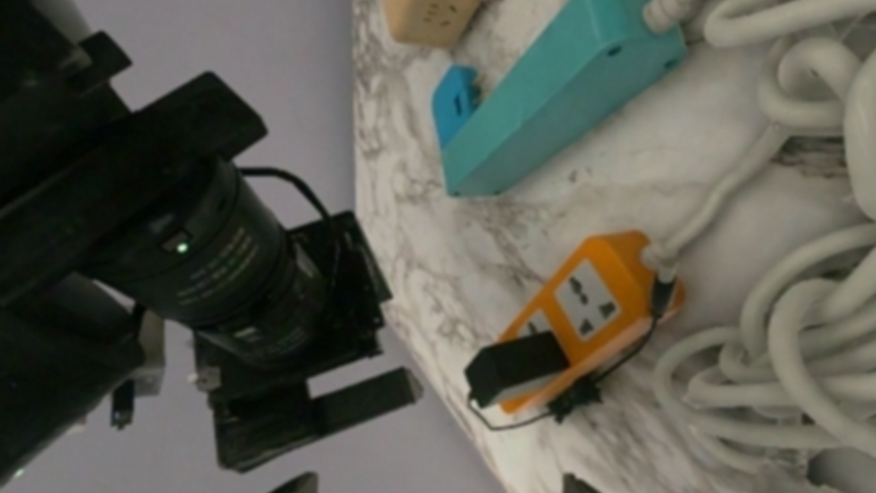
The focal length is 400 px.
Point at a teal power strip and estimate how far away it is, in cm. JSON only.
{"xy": [587, 34], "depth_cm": 16.4}
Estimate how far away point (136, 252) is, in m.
0.109
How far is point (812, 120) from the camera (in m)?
0.116
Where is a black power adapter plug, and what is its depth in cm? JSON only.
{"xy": [537, 365], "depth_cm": 22.1}
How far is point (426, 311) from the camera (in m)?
0.479
